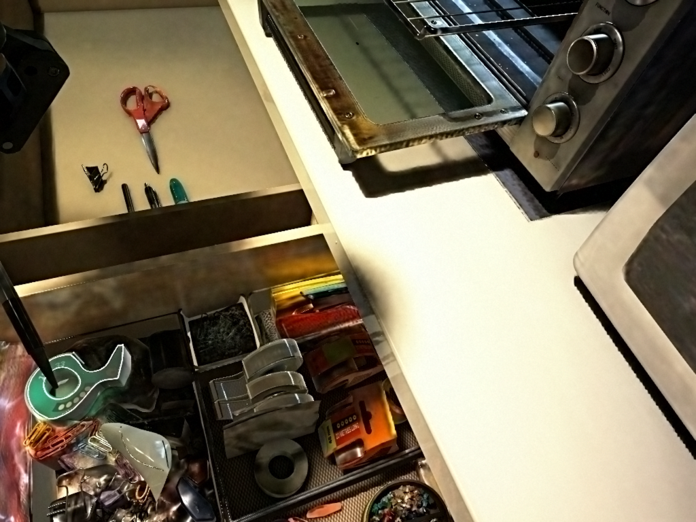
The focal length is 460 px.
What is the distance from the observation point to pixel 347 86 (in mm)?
452

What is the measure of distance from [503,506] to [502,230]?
24.9 centimetres

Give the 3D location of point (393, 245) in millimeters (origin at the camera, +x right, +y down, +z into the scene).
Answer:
(41, -14, 424)

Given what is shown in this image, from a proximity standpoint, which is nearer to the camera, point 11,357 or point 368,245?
point 368,245

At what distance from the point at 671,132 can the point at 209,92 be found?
2.388ft

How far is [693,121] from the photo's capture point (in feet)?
0.92

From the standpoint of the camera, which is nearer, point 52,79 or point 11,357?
point 52,79

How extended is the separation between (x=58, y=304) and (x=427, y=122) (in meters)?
0.39

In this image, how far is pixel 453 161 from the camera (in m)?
0.51

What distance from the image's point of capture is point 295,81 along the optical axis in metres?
0.55

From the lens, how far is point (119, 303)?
1.551ft

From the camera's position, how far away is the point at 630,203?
33.1 cm

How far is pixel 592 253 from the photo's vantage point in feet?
1.24

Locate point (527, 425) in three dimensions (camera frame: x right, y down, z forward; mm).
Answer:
(132, 121, 341)

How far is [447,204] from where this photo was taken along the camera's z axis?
46.6 cm

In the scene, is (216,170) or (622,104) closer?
(622,104)

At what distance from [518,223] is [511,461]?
9.18 inches
